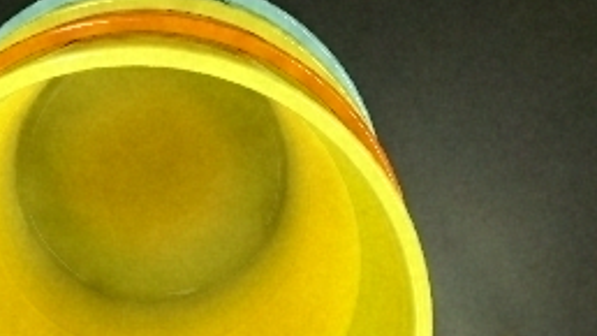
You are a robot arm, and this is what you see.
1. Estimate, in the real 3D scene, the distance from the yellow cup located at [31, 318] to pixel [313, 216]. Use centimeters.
5.2 cm
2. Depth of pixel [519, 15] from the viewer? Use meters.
0.331 m
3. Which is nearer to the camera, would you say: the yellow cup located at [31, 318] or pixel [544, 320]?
the yellow cup located at [31, 318]
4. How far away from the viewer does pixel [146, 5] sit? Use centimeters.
21.9 cm
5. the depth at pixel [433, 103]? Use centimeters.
33.5 cm
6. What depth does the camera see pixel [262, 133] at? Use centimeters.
26.7 cm
